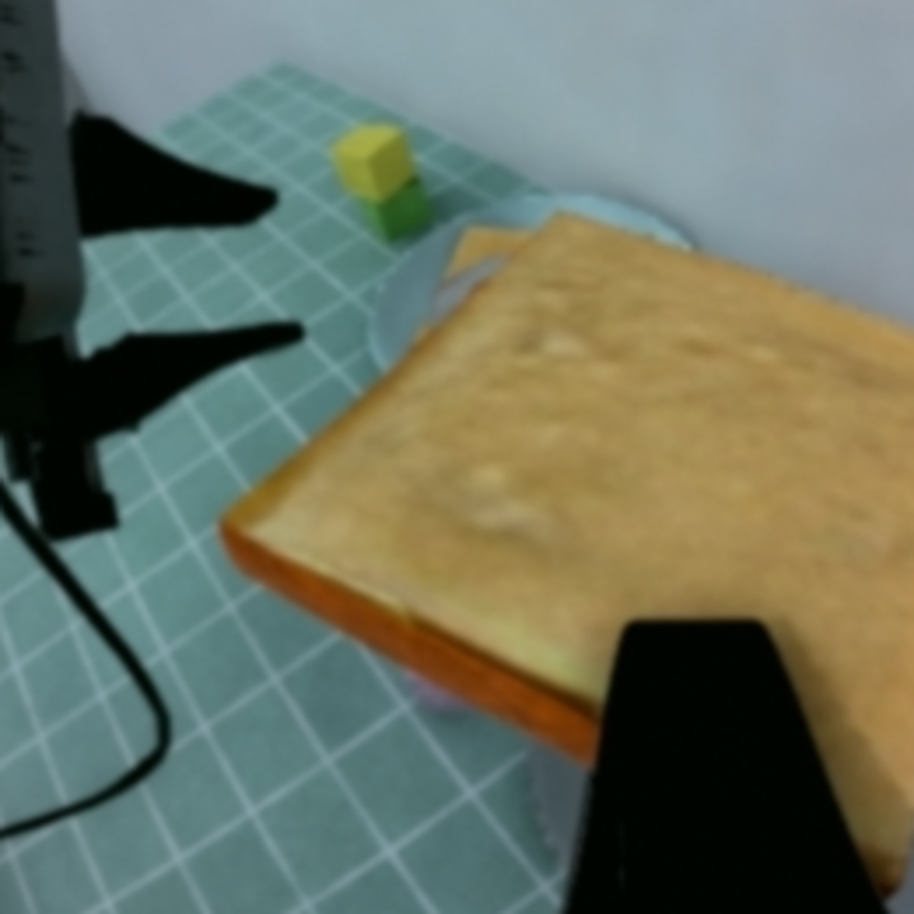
How long would a straight line from the green cube at pixel (407, 204) to the yellow cube at pixel (379, 152) be? Roughly is fine. Tell me briefly.
They're about 5 centimetres apart.
Which object, the green cube at pixel (407, 204) or the bread slice at pixel (558, 488), has more distance to the camera? Tell me briefly.
The green cube, by depth.
is the yellow cube at pixel (379, 152) thinner than 8 centimetres across
Return a boolean.
true
Work out how far the yellow cube at pixel (379, 152) is from the camera's viewpoint. Roughly is fine. Tell me briefly.
Close to 47 centimetres.
